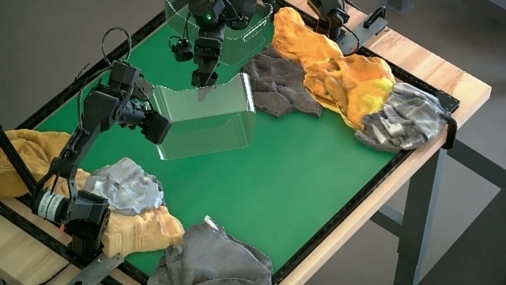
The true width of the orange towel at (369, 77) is 0.21 m.
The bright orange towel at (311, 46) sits 4.61 m from the camera.
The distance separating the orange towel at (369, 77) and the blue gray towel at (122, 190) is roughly 0.71 m.
